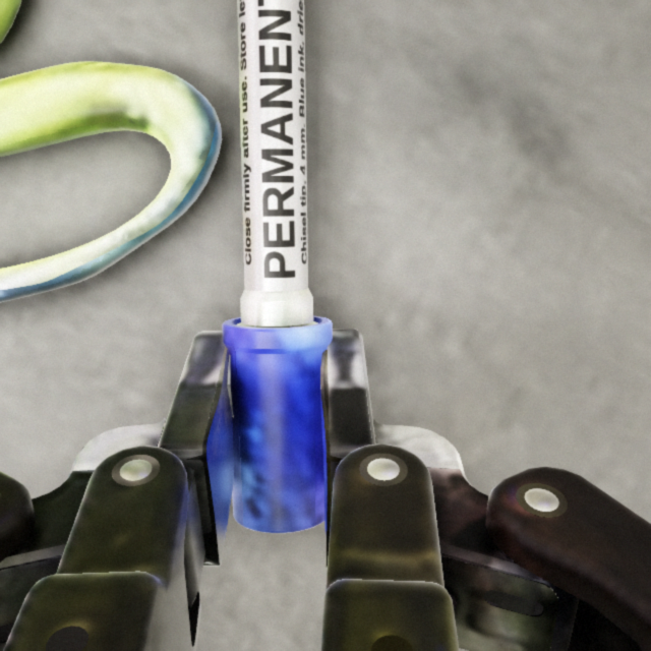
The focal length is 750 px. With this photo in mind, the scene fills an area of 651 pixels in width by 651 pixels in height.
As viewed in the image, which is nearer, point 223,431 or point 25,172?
point 223,431

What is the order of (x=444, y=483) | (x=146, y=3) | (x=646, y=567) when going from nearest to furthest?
(x=646, y=567) → (x=444, y=483) → (x=146, y=3)

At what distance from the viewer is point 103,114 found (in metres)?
0.134

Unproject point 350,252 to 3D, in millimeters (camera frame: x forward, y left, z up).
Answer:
(151, -5, 15)

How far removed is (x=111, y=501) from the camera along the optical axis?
0.087m

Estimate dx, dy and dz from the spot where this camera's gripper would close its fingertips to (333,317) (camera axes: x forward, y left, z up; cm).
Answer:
(1.5, -1.0, 1.2)

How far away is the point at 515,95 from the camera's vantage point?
0.475 ft

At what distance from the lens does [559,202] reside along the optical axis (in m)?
0.148

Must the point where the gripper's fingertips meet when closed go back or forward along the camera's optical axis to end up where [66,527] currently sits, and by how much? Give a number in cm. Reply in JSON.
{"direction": "back", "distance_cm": 4.7}

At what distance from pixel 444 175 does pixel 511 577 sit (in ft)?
0.278

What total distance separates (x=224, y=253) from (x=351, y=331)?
36 millimetres

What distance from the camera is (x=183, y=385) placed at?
0.380ft

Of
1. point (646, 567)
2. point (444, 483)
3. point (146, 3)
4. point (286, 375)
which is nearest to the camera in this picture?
point (646, 567)

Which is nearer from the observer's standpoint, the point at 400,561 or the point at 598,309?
the point at 400,561

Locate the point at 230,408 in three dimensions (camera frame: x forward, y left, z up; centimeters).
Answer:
(12.6, 1.6, -1.4)

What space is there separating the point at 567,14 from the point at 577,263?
48 mm

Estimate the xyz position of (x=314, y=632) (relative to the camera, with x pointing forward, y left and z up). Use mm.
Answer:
(165, 2, -68)

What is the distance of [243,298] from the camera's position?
126 mm

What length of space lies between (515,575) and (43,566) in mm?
55

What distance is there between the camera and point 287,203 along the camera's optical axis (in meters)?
0.122

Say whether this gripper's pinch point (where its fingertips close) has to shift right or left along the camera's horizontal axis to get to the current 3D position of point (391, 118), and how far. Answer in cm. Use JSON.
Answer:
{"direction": "right", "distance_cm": 2.1}

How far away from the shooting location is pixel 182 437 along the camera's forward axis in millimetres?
103

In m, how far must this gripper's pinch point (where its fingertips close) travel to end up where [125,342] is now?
0.038

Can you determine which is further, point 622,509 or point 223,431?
point 223,431

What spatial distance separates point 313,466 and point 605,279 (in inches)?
2.82

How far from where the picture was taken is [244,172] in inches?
4.85

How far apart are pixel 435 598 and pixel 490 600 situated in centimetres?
2.4
